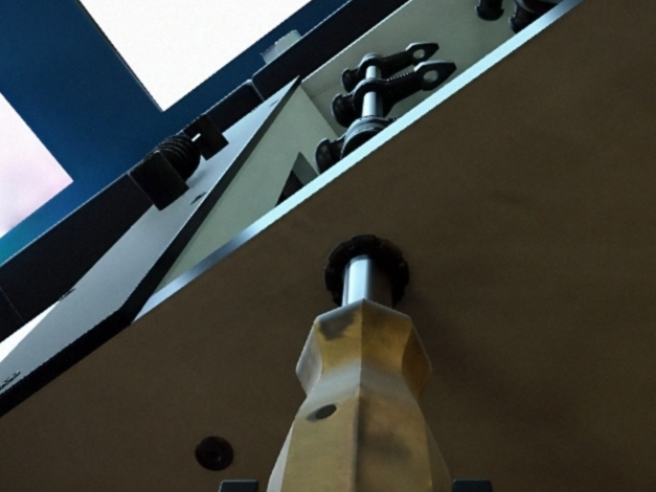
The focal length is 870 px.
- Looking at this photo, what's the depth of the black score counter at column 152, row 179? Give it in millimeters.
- about 576 mm
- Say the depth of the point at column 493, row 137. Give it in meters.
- about 0.284 m
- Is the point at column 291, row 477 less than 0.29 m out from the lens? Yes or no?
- yes
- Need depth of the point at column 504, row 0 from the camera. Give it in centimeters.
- about 94.8 cm
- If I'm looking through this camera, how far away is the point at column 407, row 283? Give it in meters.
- about 0.297 m
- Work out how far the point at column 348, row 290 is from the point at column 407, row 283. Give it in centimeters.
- about 3.3 cm
